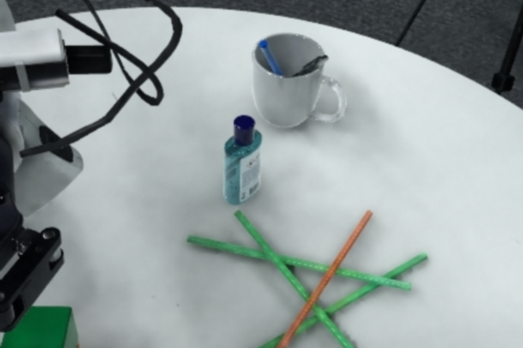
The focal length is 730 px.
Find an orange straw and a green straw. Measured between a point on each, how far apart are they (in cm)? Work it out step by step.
Orange straw: pixel (314, 294), depth ≈ 74.6 cm
Green straw: pixel (236, 247), depth ≈ 79.7 cm
Gap across the image ≈ 9.3 cm
Depth gap = 79.7 − 74.6 = 5.1 cm
Straight-line distance = √(gap across the image² + depth gap²) = √(9.3² + 5.1²) = 10.6 cm
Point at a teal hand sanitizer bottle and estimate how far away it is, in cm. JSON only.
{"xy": [240, 166], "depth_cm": 80.5}
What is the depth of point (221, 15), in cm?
111.9
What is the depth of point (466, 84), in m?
1.05
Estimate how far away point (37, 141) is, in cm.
50.7
